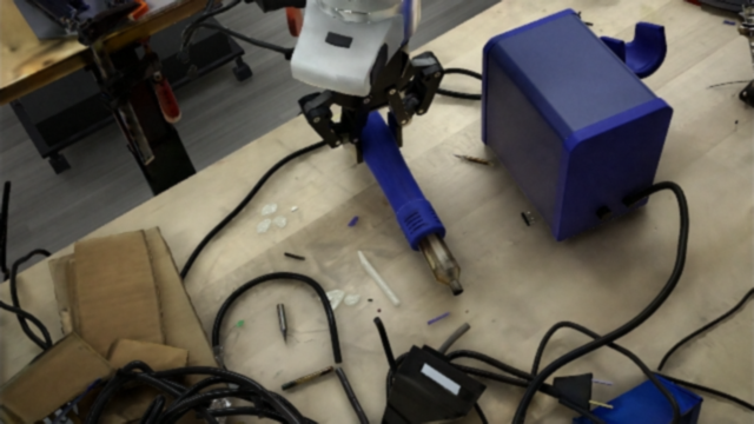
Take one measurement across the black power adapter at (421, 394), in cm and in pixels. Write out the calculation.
Physical span: about 6.0 cm
Edge pixels: (394, 378), (461, 418)
Span in the image = sqrt((461 - 394)^2 + (418 - 378)^2) = 78 px
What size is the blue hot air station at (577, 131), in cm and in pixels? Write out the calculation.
Physical span: about 20.2 cm
Edge pixels: (577, 14), (577, 234)
Span in the image = 234 - 14 = 220 px
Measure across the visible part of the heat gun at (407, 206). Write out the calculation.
Physical span: about 3.2 cm
Edge pixels: (395, 214), (425, 197)
Span in the image = sqrt((425 - 395)^2 + (214 - 197)^2) = 34 px
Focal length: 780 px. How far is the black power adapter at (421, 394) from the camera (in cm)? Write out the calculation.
Depth = focal length * physical span / span in the image = 780 * 6.0 / 78 = 60.0 cm
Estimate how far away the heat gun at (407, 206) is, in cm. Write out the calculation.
Depth = focal length * physical span / span in the image = 780 * 3.2 / 34 = 73.4 cm
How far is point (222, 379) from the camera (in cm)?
64.0
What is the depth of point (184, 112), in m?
2.26
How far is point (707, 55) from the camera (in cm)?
87.2
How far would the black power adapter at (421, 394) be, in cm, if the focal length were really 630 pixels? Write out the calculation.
Depth = focal length * physical span / span in the image = 630 * 6.0 / 78 = 48.5 cm
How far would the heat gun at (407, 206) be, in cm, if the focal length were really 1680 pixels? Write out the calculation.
Depth = focal length * physical span / span in the image = 1680 * 3.2 / 34 = 158.1 cm
